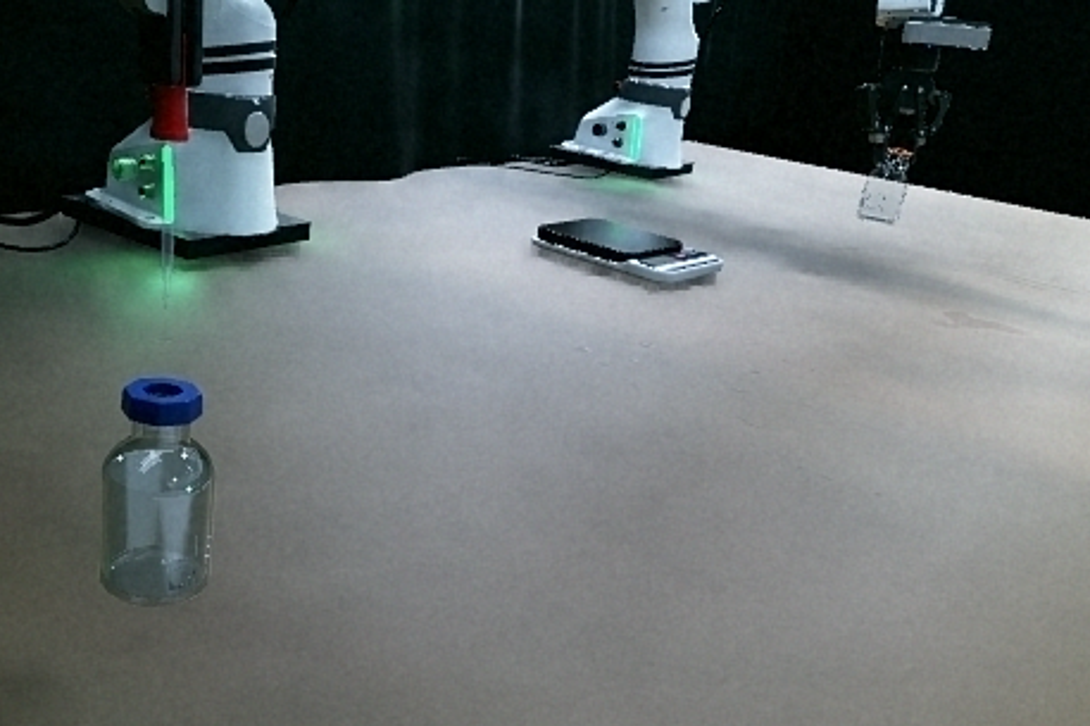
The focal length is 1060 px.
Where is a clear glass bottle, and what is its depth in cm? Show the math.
Location: (891, 193)
Edge pixels: (876, 223), (895, 147)
Size in the image = sqrt((895 - 876)^2 + (223 - 147)^2) = 78 px
Physical size ≈ 10.4 cm
Distance from the camera = focal length * physical size / size in the image = 1060 * 10.4 / 78 = 141.3 cm
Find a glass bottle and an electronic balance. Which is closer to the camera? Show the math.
Glass bottle: pixel (153, 553), depth ≈ 50.1 cm
Electronic balance: pixel (584, 239), depth ≈ 125.9 cm
Depths: 50.1 < 125.9
Answer: glass bottle
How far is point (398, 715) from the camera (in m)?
0.465
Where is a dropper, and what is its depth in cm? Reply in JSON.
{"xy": [165, 115], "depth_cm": 45.2}
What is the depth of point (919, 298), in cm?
131.0
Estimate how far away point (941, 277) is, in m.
1.441
